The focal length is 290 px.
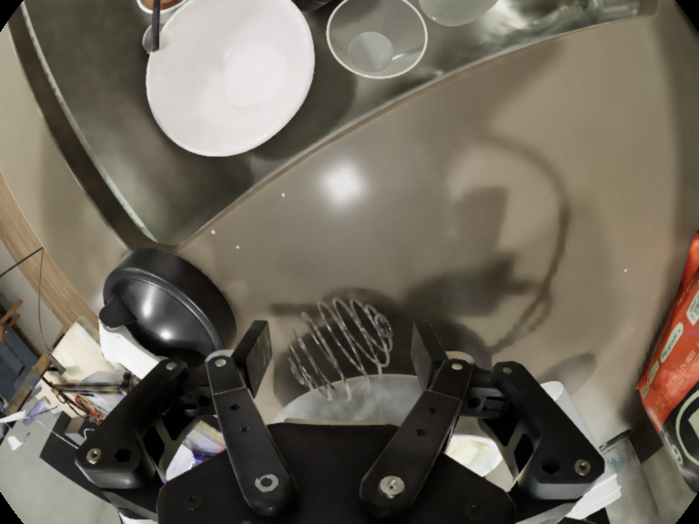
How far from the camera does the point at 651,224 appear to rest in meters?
0.125

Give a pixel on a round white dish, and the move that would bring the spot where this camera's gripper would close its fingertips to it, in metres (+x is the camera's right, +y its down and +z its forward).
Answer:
(227, 56), offset (-0.125, -0.253, 0.084)

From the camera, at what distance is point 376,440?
65mm

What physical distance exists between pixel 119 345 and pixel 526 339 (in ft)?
0.860

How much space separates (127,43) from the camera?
17.5 cm

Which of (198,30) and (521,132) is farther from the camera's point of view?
(198,30)

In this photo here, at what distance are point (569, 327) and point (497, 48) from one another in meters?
0.269

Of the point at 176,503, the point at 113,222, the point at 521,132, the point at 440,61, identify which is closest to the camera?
the point at 176,503

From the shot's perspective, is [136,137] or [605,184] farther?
[136,137]

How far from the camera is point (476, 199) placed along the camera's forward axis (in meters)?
0.126

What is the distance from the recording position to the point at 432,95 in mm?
103

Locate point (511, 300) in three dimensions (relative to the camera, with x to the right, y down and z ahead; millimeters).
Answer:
(100, 24, 157)

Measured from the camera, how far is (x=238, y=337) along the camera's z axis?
0.574 feet

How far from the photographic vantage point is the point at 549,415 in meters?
0.062

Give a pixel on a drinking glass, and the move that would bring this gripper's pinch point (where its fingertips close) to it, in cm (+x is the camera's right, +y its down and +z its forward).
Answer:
(402, 33), offset (5.2, -24.0, 5.0)

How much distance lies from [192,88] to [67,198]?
17.5 cm

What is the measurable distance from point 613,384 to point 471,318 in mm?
299

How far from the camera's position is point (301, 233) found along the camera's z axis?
0.447 ft

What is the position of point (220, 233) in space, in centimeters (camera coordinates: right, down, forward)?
(-6.6, -1.5, 13.6)
